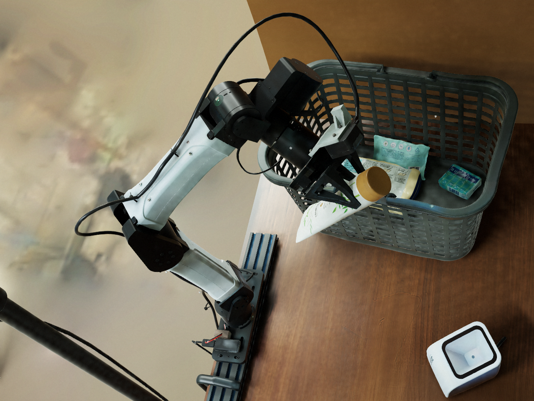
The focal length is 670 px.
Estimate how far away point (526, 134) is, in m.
1.457
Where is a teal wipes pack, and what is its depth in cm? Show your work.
Pixel: (419, 153)
Opposite edges: (373, 152), (426, 162)
Size in pixels = sqrt((426 - 373)**2 + (162 - 152)**2) = 54 px
Real size ~ 12.0 cm
Distance = focal length * real size / size in pixels = 670 * 12.0 / 54 = 148.9 cm
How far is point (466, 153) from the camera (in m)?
1.469
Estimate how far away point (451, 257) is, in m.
1.298
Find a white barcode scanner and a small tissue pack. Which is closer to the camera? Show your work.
White barcode scanner: pixel (452, 362), depth ~ 118.0 cm
Small tissue pack: pixel (458, 174), depth ~ 138.9 cm
Compare the depths: 118.0 < 138.9
Closer to the camera: white barcode scanner
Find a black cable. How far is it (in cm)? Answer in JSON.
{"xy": [86, 343], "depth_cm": 90.4}
